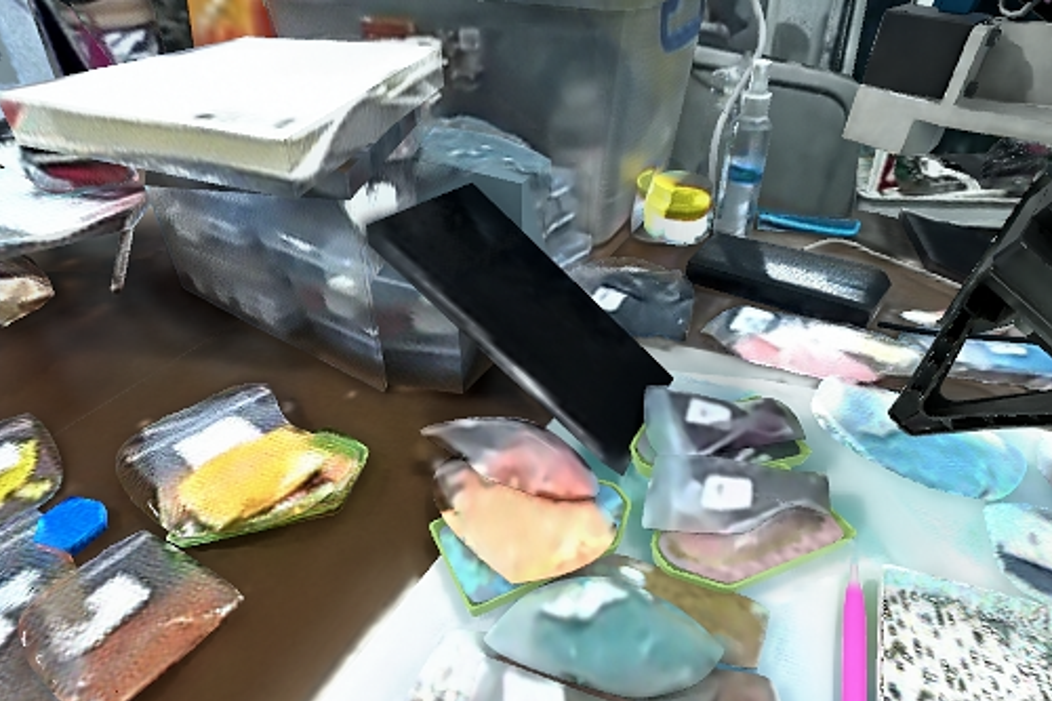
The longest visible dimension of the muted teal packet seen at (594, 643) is 6.8 centimeters.
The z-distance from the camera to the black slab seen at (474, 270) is 30.3 centimeters.
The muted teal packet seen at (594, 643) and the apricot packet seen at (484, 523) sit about 6.2 centimeters from each other.
